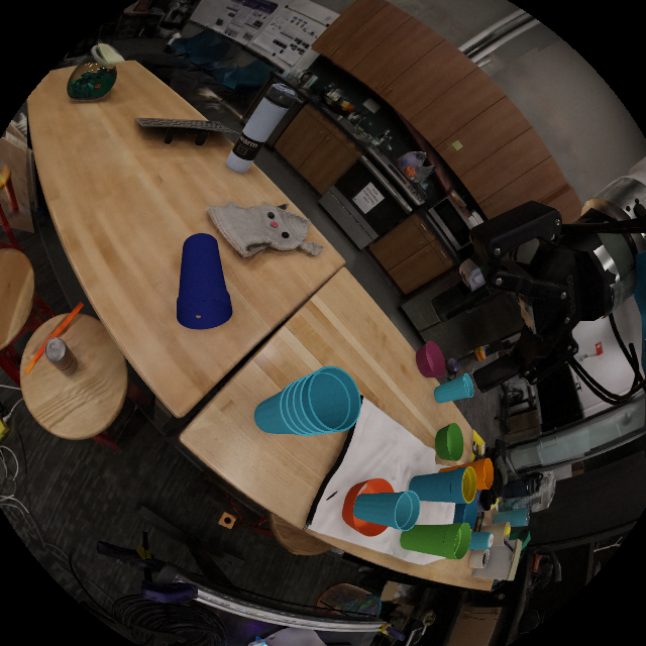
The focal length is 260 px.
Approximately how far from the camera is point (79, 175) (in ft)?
0.995

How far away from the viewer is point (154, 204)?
1.354 feet

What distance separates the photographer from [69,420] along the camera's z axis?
0.359m

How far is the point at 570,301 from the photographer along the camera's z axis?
12.3cm

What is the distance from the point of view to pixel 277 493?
1.135 feet

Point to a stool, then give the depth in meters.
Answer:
(101, 398), 0.439 meters

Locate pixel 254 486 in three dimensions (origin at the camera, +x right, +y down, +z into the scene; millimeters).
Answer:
(-105, 252, 332)

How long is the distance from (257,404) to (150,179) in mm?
540

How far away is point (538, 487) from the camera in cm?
68.6

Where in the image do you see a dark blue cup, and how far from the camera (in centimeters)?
(207, 284), 34.1 centimeters

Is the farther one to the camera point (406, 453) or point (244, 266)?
point (406, 453)

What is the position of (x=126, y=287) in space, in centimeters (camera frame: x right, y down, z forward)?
(-31.9, -5.8, 32.9)

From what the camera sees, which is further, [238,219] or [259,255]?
[259,255]

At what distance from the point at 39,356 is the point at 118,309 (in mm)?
401

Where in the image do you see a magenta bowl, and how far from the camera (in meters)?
(433, 368), 0.778 meters

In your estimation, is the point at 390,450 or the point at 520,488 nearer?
the point at 390,450

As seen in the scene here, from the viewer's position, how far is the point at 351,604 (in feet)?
2.693

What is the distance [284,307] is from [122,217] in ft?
1.265

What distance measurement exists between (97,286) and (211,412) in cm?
27.7

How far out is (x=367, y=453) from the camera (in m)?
0.484
